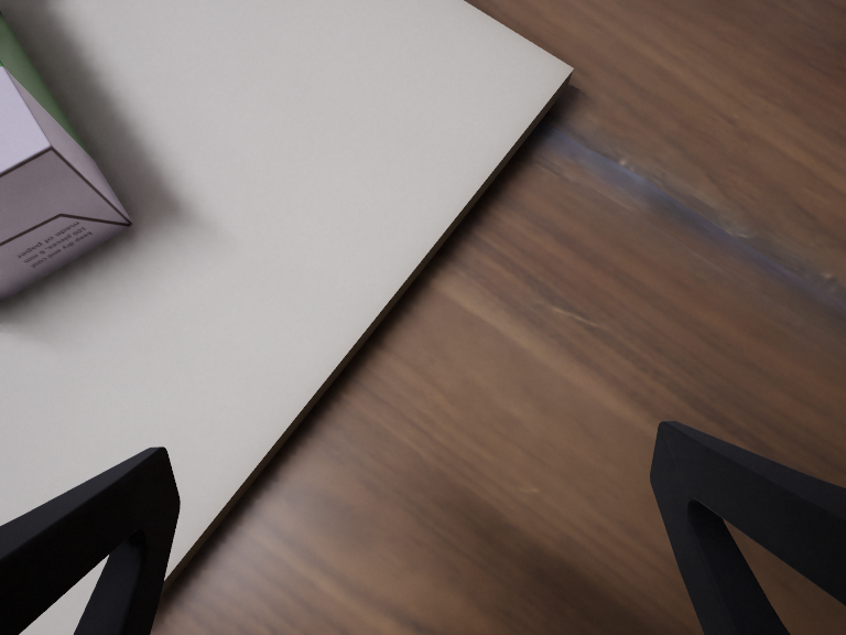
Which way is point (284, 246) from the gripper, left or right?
Looks like left.
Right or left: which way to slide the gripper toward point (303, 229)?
I'm going with left.
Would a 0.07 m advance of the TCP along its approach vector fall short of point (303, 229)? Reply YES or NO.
YES
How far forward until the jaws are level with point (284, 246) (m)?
That'd be 0.141 m.
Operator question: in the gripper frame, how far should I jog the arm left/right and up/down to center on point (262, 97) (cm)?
Shift 5.8 cm left and 4.3 cm up.
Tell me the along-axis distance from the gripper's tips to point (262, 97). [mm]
Something like 187 mm.
